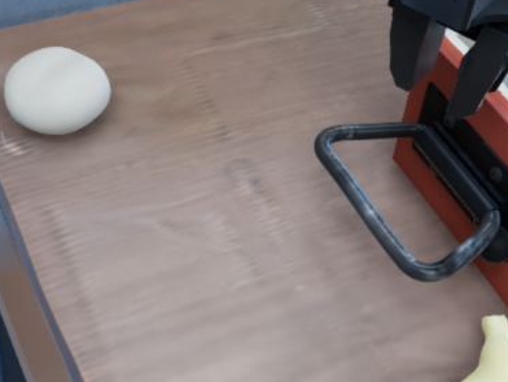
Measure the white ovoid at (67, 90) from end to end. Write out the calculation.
Actual span ≈ 5.5 cm
Endpoints: (4, 90), (109, 90)
Span in the image = 109 − 4 = 105 px
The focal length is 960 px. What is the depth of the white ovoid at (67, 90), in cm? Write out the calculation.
Distance = focal length × actual span ÷ span in the image = 960 × 5.5 ÷ 105 = 50.3 cm
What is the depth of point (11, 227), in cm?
48.5
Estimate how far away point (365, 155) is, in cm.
53.0
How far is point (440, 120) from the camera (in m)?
0.475
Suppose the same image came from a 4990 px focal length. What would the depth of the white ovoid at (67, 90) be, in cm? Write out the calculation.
Distance = focal length × actual span ÷ span in the image = 4990 × 5.5 ÷ 105 = 261.4 cm
